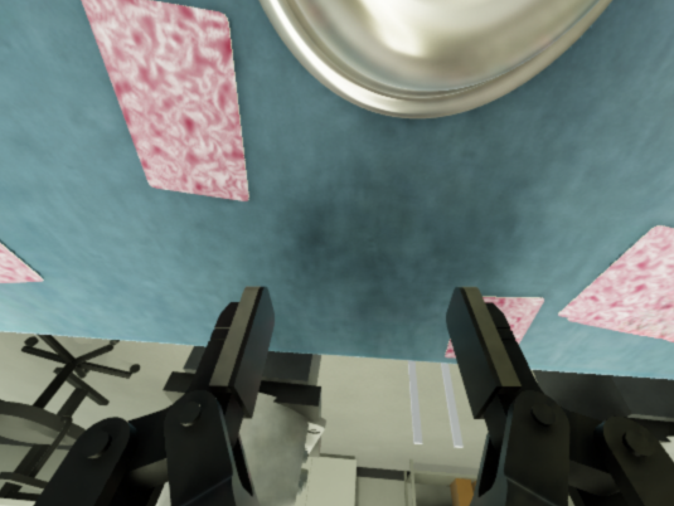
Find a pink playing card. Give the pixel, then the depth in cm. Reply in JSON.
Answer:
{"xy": [174, 112], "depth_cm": 14.5}

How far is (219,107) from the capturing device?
141mm

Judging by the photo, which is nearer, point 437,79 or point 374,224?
point 437,79

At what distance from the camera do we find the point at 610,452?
0.211 feet

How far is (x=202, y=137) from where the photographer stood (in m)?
0.15

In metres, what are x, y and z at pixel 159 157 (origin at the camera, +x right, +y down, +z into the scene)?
(-0.093, -0.051, 0.163)

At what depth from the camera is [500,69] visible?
87mm

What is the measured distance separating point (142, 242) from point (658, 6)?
281 millimetres

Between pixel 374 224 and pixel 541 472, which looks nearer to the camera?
pixel 541 472

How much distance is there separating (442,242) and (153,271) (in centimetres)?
20.8

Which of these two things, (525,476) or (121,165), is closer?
(525,476)

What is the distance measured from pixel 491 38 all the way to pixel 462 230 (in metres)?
0.11

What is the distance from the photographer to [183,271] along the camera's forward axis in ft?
0.75

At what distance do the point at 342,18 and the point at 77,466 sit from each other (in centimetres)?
12.4

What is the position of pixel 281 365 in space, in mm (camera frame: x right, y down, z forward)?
(-62, 128, 351)

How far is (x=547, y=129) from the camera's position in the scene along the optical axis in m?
0.13

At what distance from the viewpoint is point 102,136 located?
160 millimetres

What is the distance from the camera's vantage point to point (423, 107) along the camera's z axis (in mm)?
129
